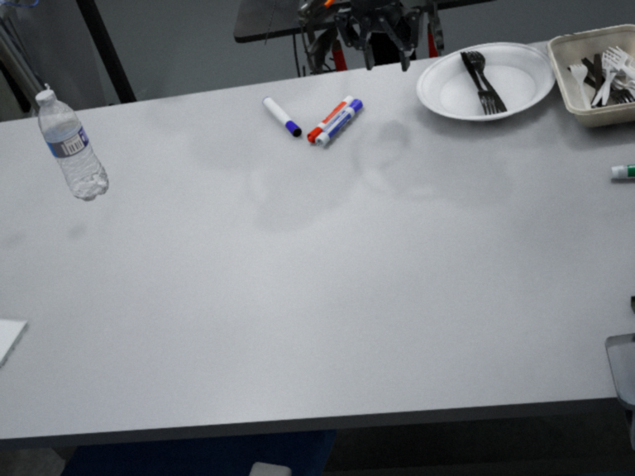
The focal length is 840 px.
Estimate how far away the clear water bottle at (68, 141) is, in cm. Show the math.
True span ≈ 17.3 cm
Edges: (49, 104), (96, 196)
Span in pixels = √((96 - 49)² + (196 - 104)²) = 103 px
Distance = focal length × true span / span in pixels = 840 × 17.3 / 103 = 141.1 cm
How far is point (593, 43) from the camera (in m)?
1.380
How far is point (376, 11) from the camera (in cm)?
127.4
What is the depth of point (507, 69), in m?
1.431
